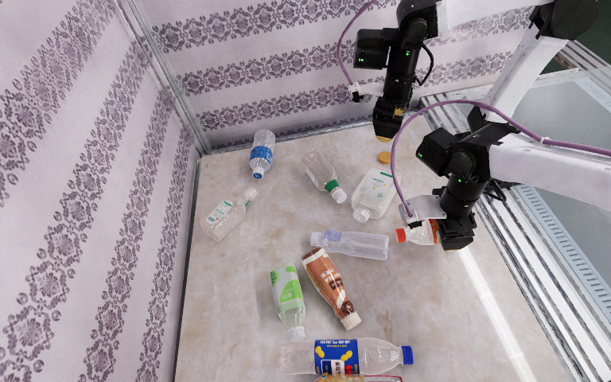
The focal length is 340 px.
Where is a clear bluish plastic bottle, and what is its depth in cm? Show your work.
Location: (346, 247)
Edges: (315, 239), (388, 248)
Size in pixels = √((388 - 315)² + (248 - 239)²) = 74 px
Physical size ≈ 15.9 cm
Distance from the camera = focal length × physical size / size in pixels = 340 × 15.9 / 74 = 73.1 cm
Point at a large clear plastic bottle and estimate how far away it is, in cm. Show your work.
Location: (371, 191)
Edges: (359, 182), (391, 200)
Size in pixels = √((391 - 359)² + (200 - 182)²) = 37 px
Physical size ≈ 8.8 cm
Distance from the camera = focal length × physical size / size in pixels = 340 × 8.8 / 37 = 80.9 cm
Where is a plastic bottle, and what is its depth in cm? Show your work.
Location: (298, 357)
Edges: (281, 356), (405, 356)
Size in pixels = 405 - 281 = 124 px
Physical size ≈ 21.7 cm
Distance from the camera = focal length × physical size / size in pixels = 340 × 21.7 / 124 = 59.5 cm
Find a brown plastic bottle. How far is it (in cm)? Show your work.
Location: (324, 273)
Edges: (308, 250), (350, 316)
Size in pixels = √((350 - 308)² + (316 - 250)²) = 78 px
Physical size ≈ 15.7 cm
Distance from the camera = focal length × physical size / size in pixels = 340 × 15.7 / 78 = 68.4 cm
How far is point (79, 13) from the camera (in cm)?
60.8
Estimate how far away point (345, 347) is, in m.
0.592
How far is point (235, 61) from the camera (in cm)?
92.1
